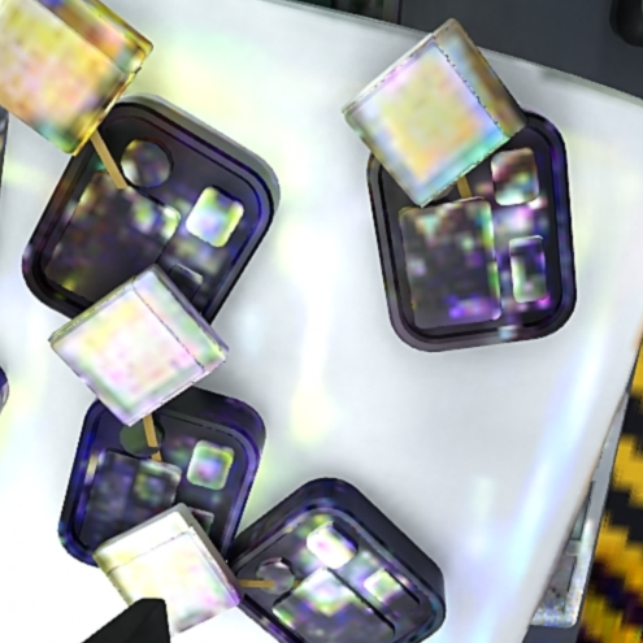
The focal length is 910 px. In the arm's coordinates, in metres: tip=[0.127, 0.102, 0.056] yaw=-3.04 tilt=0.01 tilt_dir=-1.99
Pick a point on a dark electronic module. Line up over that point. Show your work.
Dark electronic module: at (337, 624)
Spot straight below the gripper: (408, 333)
Gap right in the picture: about -0.016 m
Gap up in the picture: about -0.080 m
Picture right, in the arm's axes = (cos(yaw), sin(yaw)) = (cos(-3.04), sin(-3.04)) = (-0.995, -0.101)
Picture up, in the arm's axes = (-sin(yaw), cos(yaw)) = (0.101, -0.995)
Move = gap right * picture right + gap up * picture up = -0.016 * (-0.995, -0.101) + (-0.080) * (0.101, -0.995) = (0.008, 0.081) m
Goal = tip + move = (0.127, 0.102) + (0.008, 0.081) = (0.135, 0.183) m
Distance to move = sqrt(0.008^2 + 0.081^2) = 0.081 m
Lined up before moving (within 0.02 m)? 0.081 >= 0.02, so no
